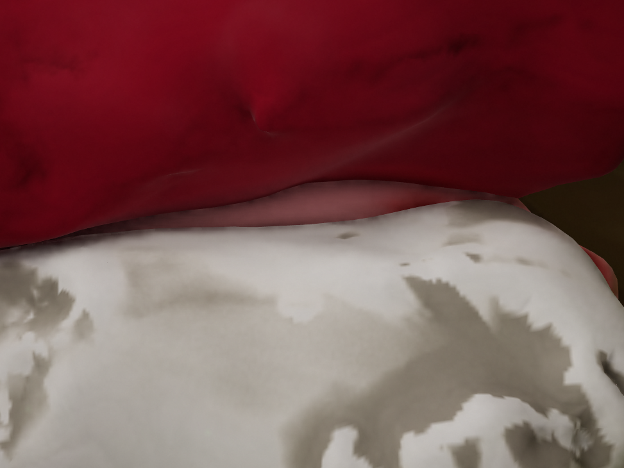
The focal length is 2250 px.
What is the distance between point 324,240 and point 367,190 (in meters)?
0.034

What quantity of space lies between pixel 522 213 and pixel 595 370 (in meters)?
0.047

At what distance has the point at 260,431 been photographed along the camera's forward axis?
1.533 feet

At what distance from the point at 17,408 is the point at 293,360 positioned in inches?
2.33

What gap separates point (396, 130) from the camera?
479mm

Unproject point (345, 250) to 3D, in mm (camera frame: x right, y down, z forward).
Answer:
(7, 4, 480)

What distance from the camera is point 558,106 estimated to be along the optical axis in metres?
0.492

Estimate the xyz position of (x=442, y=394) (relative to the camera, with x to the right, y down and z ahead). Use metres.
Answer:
(0.027, 0.033, 0.464)

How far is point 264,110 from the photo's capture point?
1.519 ft

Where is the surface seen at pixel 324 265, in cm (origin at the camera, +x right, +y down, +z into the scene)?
(0.3, 0.7, 47.7)

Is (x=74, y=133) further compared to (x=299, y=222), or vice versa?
(x=299, y=222)

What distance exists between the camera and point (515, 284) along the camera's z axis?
47.3 centimetres

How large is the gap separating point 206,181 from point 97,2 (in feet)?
0.149

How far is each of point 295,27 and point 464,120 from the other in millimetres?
55

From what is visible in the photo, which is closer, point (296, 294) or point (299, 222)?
point (296, 294)

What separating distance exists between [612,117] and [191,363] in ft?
0.352

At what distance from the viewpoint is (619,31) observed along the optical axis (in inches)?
18.93

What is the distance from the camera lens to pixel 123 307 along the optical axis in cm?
47.5

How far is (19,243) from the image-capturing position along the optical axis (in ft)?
1.589

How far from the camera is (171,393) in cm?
47.1
